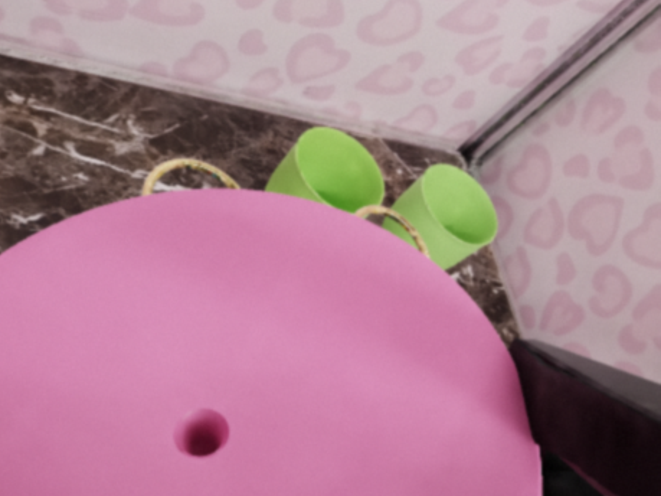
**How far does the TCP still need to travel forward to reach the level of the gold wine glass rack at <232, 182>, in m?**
0.253

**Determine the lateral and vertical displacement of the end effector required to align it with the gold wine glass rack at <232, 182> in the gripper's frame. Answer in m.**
0.016 to the left, then 0.059 down

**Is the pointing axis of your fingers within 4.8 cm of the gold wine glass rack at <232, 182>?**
No.

